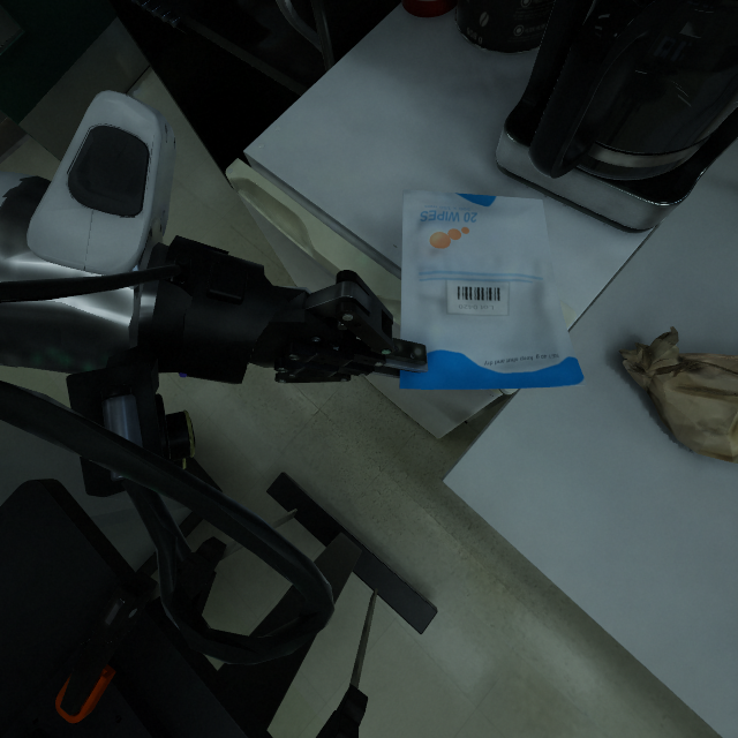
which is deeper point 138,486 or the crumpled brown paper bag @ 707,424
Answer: the crumpled brown paper bag @ 707,424
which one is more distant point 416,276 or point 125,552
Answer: point 125,552
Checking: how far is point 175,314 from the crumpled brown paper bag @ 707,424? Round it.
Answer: 56 cm
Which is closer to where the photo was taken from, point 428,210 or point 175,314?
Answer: point 175,314
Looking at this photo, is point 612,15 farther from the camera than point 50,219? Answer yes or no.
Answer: yes
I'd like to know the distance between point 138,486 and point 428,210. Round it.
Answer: 31 cm
